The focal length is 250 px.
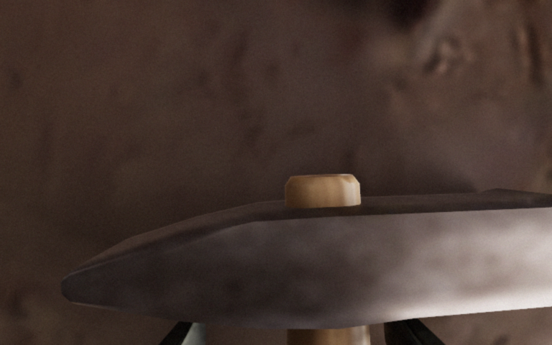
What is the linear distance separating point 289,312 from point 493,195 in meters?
0.082

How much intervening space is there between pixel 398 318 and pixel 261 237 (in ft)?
0.146

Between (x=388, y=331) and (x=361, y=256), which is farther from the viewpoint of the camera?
(x=388, y=331)

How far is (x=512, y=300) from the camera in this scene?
0.071 m

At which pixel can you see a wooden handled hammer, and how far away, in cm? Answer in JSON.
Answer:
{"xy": [458, 247], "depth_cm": 6.9}

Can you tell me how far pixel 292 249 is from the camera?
6.6 centimetres

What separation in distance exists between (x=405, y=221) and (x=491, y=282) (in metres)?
0.031

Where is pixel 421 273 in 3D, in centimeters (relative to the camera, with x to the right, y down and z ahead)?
(4.0, 2.8, 6.9)

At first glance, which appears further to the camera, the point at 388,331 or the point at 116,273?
the point at 388,331

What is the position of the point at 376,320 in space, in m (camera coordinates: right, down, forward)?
(0.028, 0.041, 0.069)

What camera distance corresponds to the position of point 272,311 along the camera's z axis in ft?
0.220

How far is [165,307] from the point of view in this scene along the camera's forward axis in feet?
0.217

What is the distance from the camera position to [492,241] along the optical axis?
0.069 metres

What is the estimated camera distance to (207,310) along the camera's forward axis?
6.7cm

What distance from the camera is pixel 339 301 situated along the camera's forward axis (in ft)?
0.217

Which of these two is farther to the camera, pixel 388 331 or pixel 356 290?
pixel 388 331

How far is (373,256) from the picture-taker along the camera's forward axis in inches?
2.63
